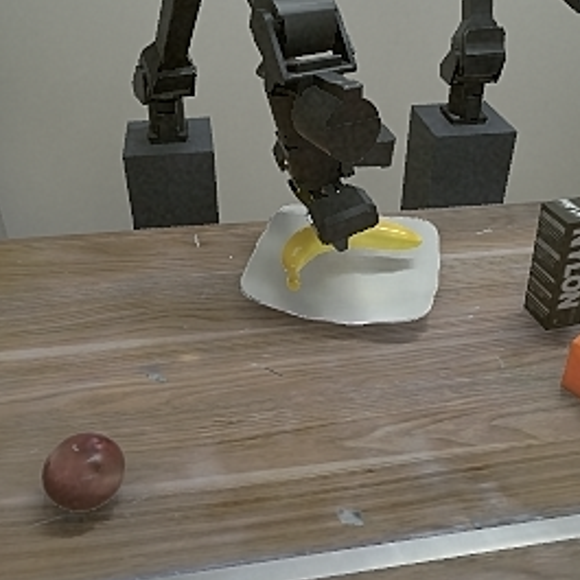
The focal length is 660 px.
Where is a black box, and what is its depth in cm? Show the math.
Location: (570, 274)
Edges: (550, 330), (577, 197)
Apparent span = √((577 − 550)² + (330 − 197)²) = 136 px
Real span ≈ 13.8 cm
Depth = focal length × real span / apparent span = 660 × 13.8 / 136 = 67.0 cm
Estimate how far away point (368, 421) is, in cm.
57.7
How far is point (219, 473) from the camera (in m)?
0.53
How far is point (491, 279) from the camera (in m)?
0.75
